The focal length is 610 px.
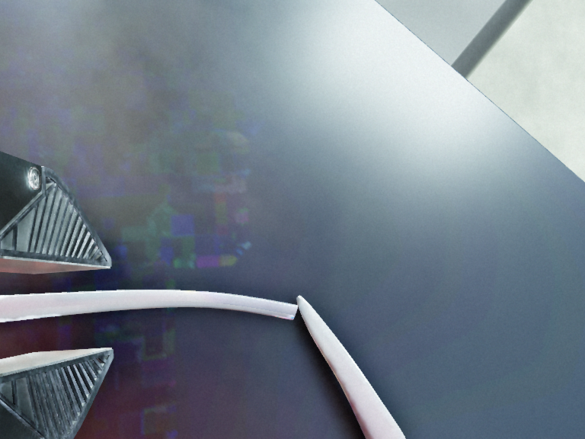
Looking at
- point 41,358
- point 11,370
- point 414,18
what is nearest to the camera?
point 11,370

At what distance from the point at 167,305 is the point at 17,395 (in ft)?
0.24

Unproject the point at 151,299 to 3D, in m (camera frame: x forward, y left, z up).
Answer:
(0.214, 0.049, -0.028)

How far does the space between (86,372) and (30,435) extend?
3.2 centimetres

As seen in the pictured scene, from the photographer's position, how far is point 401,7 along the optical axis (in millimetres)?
986

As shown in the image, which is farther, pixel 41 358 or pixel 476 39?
pixel 476 39

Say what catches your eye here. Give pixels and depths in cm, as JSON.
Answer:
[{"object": "slim utensil", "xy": [382, 424], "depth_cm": 20.6}]

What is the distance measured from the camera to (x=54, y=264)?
6.59 inches

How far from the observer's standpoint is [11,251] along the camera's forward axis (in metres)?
0.14

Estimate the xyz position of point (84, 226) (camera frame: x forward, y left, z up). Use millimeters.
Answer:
(182, 62, -2)

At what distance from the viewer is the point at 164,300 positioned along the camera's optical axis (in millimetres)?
214

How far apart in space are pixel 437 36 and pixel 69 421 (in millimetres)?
941

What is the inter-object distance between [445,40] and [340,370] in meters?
0.88

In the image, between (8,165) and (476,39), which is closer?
(8,165)

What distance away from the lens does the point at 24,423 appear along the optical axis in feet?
0.47

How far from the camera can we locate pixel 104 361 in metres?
0.19

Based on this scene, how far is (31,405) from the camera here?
0.15 m

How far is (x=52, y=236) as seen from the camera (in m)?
0.16
